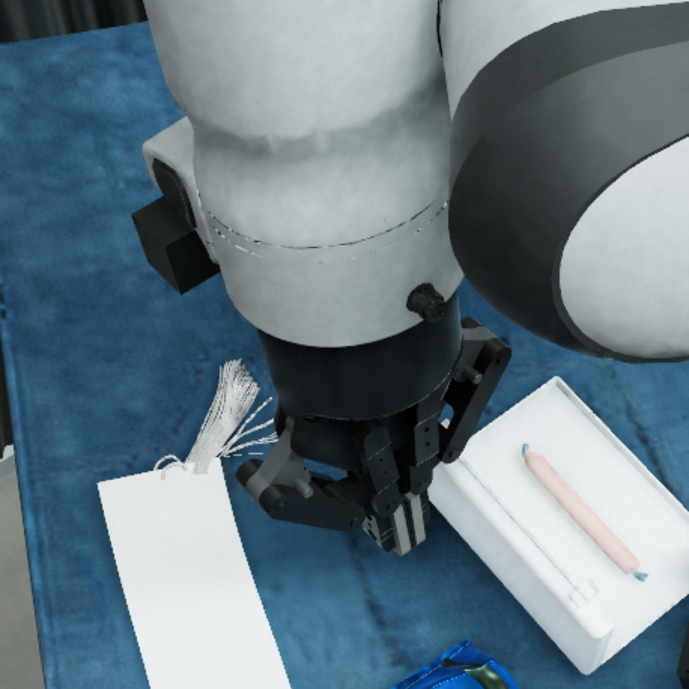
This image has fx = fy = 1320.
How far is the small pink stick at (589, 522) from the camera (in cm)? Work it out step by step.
Real size ~ 9.6 cm
Edge pixels: (522, 449), (643, 580)
Size in the image = sqrt((643 - 522)**2 + (580 - 449)**2) = 178 px
Distance = focal length * real size / size in the image = 1320 * 9.6 / 178 = 71.2 cm
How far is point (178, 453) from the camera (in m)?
0.725
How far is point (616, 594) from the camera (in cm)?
69.6
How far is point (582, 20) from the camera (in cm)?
29.6
